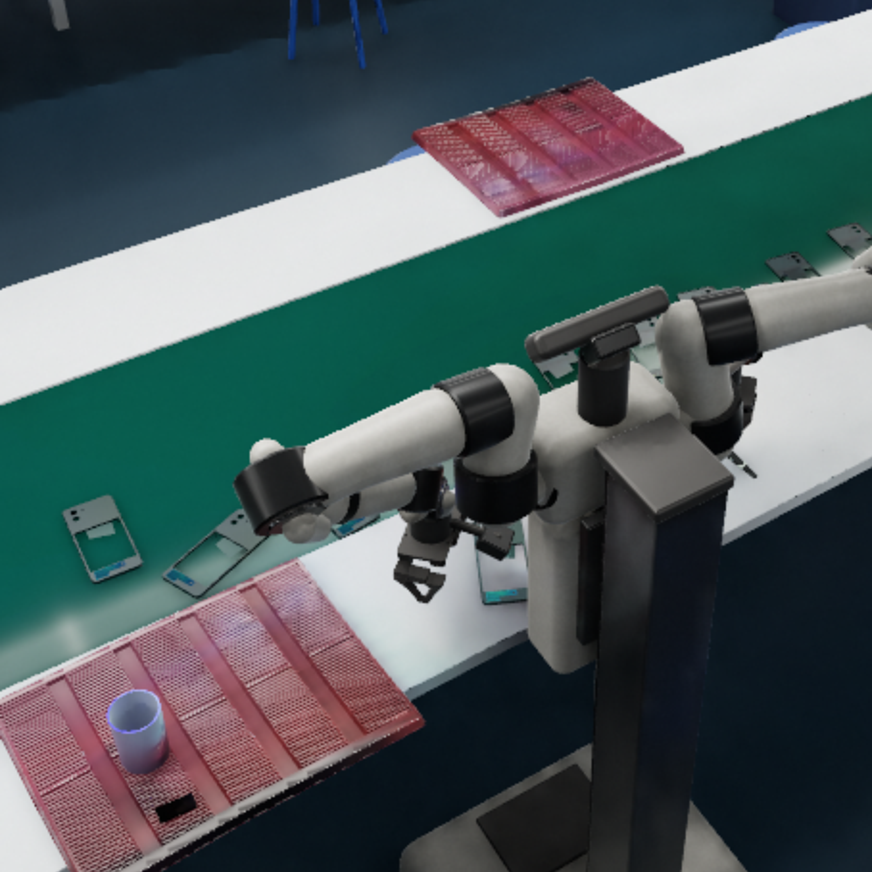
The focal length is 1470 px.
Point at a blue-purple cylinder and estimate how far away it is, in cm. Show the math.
Location: (125, 715)
Endpoints: (127, 691), (152, 772)
Apparent size = √((152 − 127)² + (772 − 691)²) = 85 px
Physical size ≈ 10.8 cm
Depth = focal length × physical size ÷ apparent size = 1470 × 10.8 ÷ 85 = 186.8 cm
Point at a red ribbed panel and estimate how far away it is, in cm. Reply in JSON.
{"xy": [521, 171], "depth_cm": 293.3}
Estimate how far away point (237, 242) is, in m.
2.74
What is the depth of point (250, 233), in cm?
276.3
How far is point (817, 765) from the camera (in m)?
2.77
